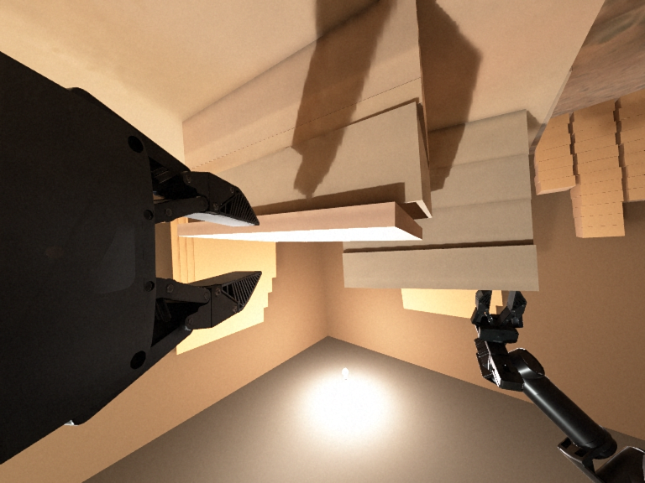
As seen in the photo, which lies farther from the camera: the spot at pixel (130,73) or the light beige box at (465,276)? the light beige box at (465,276)
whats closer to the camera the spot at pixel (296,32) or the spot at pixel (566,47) the spot at pixel (296,32)
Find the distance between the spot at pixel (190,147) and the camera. about 33.5 cm
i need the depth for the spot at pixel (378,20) about 18.8 cm
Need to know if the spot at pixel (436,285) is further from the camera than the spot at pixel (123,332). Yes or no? yes
